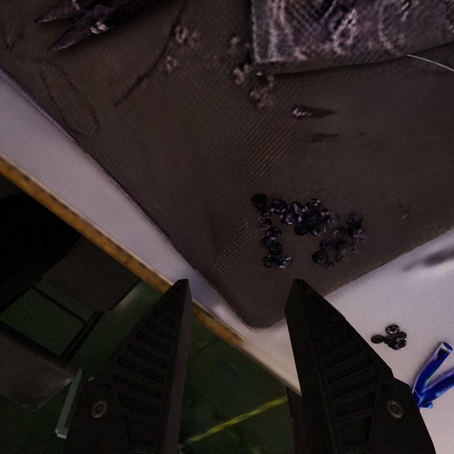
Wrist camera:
How far should the end effector advance along its axis to be level with the point at (x=358, y=6) (mm)?

81 millimetres

How far must the arm move sideways so the gripper is aligned with the dark snips at (x=128, y=10) (mm)?

left 53 millimetres

How far would my fingertips travel in a straight line to get to the point at (x=70, y=38) (mm)?

155 millimetres

For alignment with the point at (x=41, y=90), would you move the gripper left or right?

left

Should the hand be moved left or right to match up with the point at (x=358, y=6)?

right

